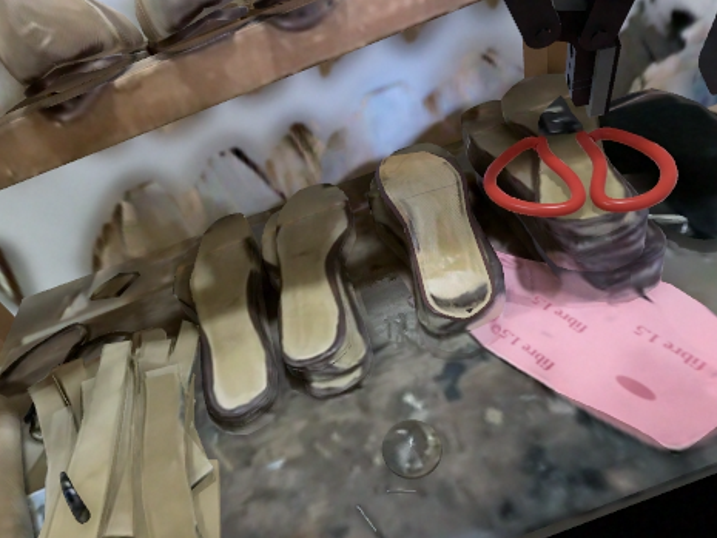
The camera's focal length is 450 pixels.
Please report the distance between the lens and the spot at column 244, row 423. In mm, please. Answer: 326
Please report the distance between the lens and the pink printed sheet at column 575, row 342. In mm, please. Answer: 321
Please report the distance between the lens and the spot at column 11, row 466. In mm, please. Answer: 340
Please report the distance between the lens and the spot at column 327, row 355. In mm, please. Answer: 330
